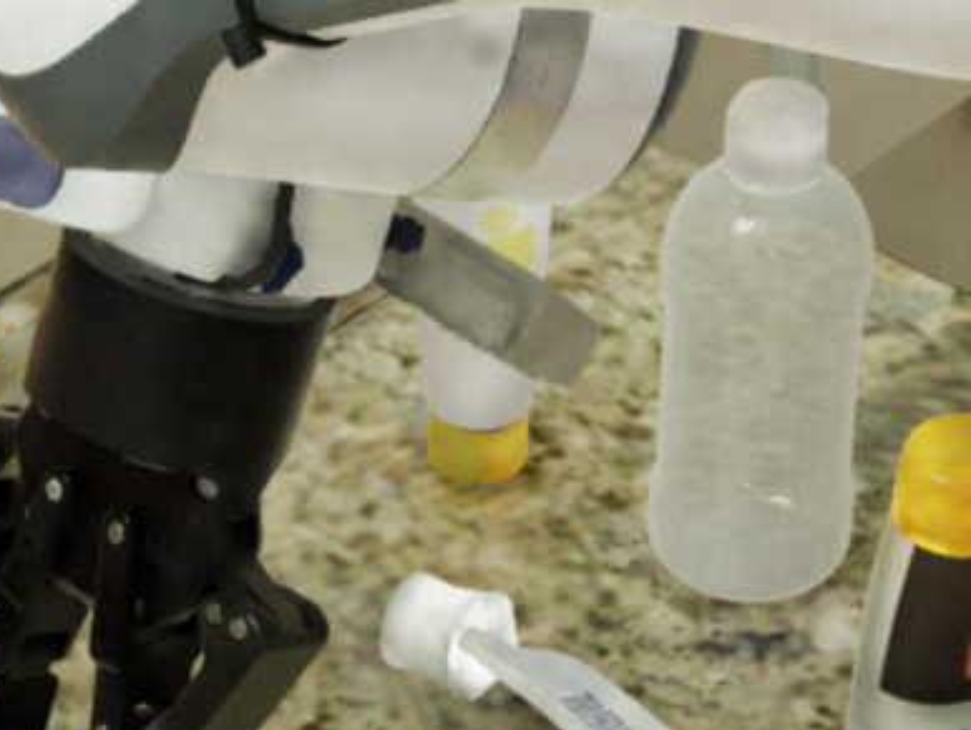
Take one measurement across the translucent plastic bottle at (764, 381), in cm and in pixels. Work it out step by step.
True span ~ 5.6 cm
Endpoints: (662, 376), (857, 386)
Span in the image = sqrt((857 - 662)**2 + (386 - 376)**2) = 195 px
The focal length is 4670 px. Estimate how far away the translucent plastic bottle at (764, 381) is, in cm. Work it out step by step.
Distance = focal length * true span / span in the image = 4670 * 5.6 / 195 = 134.1 cm
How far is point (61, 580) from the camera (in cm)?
126.9
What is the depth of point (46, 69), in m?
1.053
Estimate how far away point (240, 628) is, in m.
1.217
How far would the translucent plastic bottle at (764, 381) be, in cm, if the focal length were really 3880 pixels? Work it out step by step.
Distance = focal length * true span / span in the image = 3880 * 5.6 / 195 = 111.4 cm
